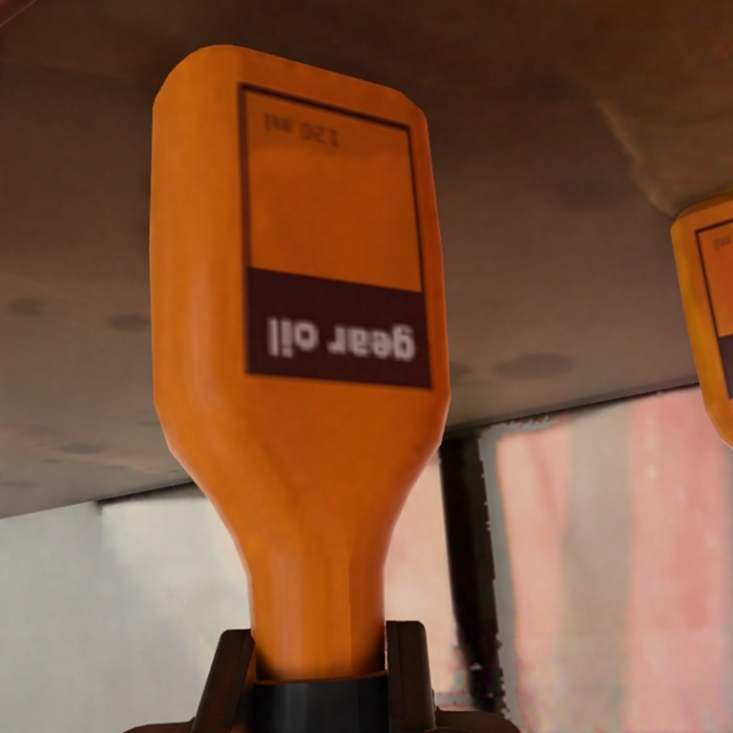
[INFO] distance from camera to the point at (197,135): 6.3in.
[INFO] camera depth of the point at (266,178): 6.3in.
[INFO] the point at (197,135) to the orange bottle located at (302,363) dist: 1.8in.
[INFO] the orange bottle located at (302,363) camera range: 6.0in.
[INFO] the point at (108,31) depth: 7.7in.
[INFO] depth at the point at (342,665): 5.7in.
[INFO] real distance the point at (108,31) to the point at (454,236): 5.6in.
